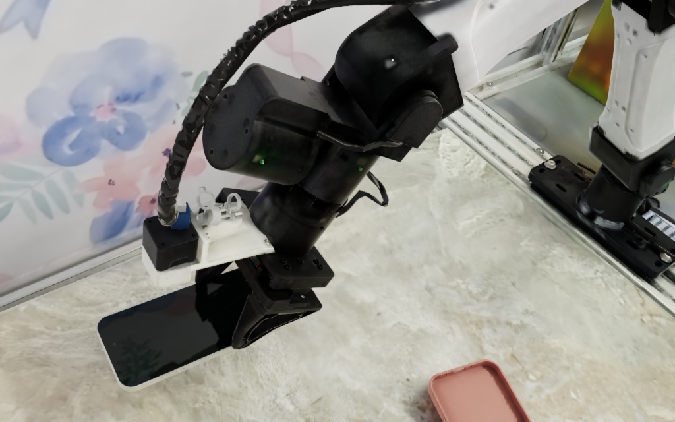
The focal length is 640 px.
The distance from the camera to the black phone at (156, 351) is 519 millimetres.
From the lens, the point at (442, 58) is about 414 millimetres away.
The black phone at (156, 351) lies at a distance from the point at (442, 58) of about 322 millimetres.
Of the point at (570, 273) and the point at (668, 399), the lower depth value goes to the point at (668, 399).
